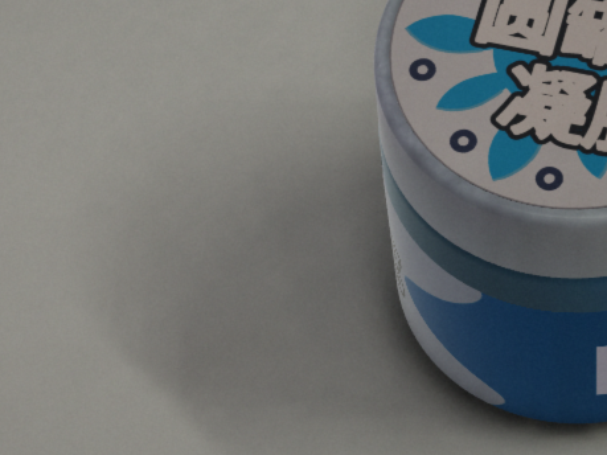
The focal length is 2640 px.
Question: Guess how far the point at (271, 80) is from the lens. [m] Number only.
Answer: 0.504

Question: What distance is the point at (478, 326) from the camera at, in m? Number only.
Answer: 0.438

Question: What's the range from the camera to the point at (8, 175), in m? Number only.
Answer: 0.499

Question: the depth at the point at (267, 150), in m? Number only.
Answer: 0.496

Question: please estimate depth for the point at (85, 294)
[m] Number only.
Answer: 0.484

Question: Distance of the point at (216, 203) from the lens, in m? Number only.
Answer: 0.492

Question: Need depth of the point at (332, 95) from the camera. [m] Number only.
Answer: 0.501

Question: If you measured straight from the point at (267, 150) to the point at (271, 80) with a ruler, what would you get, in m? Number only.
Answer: 0.016

